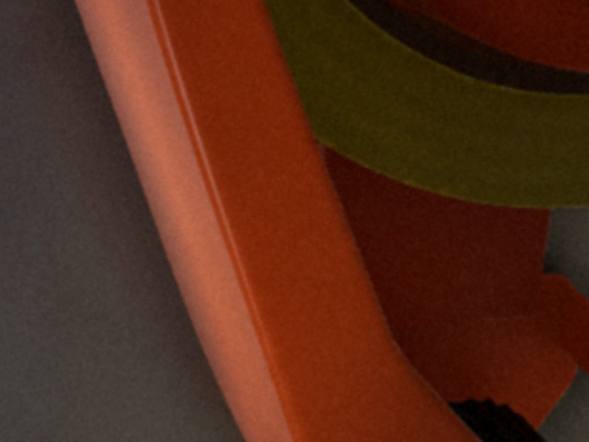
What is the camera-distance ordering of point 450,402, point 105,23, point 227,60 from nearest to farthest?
point 227,60 < point 105,23 < point 450,402

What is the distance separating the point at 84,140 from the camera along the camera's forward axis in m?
0.168

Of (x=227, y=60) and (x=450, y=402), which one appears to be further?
(x=450, y=402)

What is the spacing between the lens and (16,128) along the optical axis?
0.165 m

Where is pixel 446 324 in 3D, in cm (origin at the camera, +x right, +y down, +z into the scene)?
(2.1, 1.4, 18.6)

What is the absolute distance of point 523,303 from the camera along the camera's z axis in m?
0.186

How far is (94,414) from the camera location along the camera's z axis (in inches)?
7.10

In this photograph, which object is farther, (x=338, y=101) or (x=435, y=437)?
(x=338, y=101)

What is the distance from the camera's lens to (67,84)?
0.540 feet

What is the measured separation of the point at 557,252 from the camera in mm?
192

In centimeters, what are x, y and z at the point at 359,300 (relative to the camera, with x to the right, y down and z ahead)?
(0.5, 0.6, 10.2)

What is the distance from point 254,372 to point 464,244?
0.234 feet

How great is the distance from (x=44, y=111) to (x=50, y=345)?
0.032 m

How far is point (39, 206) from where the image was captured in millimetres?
169

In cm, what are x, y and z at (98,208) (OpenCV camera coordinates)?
(-2.5, -0.2, 17.1)

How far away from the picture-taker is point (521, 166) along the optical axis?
0.142 meters

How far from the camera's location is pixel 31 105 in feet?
0.539

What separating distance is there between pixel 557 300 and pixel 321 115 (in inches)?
2.71

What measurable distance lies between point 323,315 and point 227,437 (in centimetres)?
9.0

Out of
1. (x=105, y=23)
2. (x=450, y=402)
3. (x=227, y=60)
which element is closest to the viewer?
(x=227, y=60)

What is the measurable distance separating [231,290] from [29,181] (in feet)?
0.221

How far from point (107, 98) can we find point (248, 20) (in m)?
0.077

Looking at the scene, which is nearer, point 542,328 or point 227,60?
point 227,60
